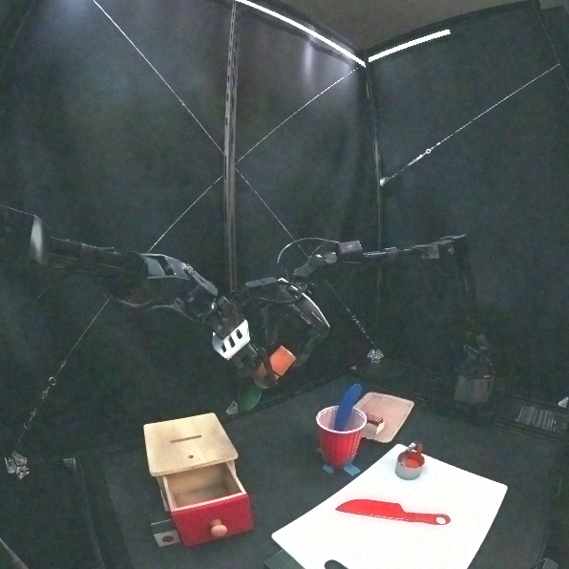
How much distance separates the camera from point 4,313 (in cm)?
36.8

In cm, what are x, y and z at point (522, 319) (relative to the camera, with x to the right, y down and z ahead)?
(71.0, 9.9, 65.9)

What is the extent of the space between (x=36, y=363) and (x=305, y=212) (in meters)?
0.77

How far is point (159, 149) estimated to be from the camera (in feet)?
1.77

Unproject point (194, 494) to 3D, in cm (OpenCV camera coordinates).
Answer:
(-16.3, 37.4, 40.9)

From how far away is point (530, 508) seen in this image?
270mm

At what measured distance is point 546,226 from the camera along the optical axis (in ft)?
1.83

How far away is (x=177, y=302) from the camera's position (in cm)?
42.2

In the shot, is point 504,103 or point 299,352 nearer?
point 299,352

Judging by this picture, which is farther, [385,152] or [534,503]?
[385,152]

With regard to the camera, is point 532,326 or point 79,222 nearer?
point 79,222

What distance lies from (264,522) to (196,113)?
83.8cm

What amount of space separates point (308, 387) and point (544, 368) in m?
0.75

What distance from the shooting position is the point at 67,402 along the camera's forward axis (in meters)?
0.45

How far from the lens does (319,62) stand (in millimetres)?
817

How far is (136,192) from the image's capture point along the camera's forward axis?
525 millimetres

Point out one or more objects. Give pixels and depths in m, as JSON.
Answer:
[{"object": "red plastic cup", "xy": [343, 446], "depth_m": 0.479}, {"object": "wooden box", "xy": [176, 454], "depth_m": 0.398}, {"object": "silver metal container", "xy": [407, 472], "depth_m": 0.431}, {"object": "white cutting board", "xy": [347, 537], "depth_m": 0.320}]

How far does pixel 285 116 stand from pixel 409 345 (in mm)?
869
